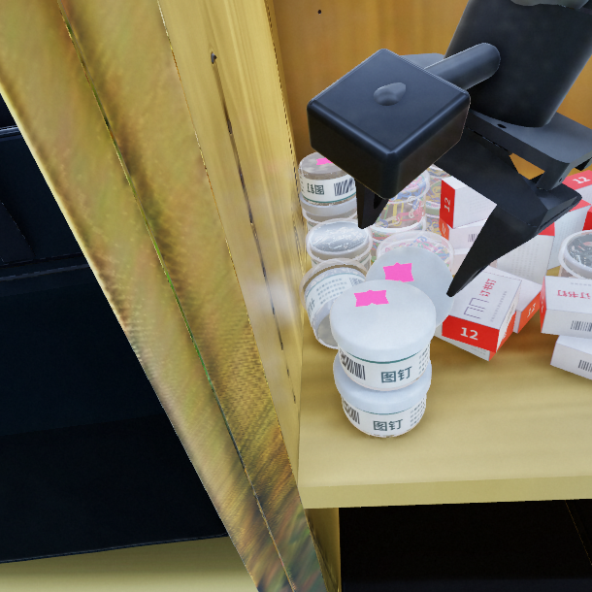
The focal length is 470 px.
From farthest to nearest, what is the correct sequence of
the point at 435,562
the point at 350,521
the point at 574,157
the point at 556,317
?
the point at 350,521, the point at 435,562, the point at 556,317, the point at 574,157

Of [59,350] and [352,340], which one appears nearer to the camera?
[352,340]

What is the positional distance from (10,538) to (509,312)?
440mm

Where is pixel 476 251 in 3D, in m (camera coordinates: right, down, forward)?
(0.089, -0.022, 0.229)

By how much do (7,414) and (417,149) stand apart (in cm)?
36.2

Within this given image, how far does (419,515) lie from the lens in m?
0.486

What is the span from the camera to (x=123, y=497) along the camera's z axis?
0.392 meters

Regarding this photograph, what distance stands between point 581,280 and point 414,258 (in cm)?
11.2

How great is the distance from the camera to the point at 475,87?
19.7 centimetres

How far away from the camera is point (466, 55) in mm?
176

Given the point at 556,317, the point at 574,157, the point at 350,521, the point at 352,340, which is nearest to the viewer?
the point at 574,157

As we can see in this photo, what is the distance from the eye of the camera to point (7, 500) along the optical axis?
1.290 ft

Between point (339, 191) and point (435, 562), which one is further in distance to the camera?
point (435, 562)

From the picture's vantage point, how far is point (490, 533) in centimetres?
46.3

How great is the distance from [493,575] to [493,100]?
42.5 cm

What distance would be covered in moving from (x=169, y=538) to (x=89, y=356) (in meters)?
0.180

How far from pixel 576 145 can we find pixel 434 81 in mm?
87

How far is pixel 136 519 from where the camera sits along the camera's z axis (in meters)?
0.401

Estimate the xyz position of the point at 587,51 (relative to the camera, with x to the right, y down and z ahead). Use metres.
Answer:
(0.118, -0.099, 0.186)

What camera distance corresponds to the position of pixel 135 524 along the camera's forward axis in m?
0.403

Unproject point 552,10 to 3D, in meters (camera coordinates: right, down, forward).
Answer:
(0.096, -0.107, 0.171)

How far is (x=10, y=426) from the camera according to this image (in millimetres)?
366

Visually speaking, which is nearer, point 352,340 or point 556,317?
point 352,340
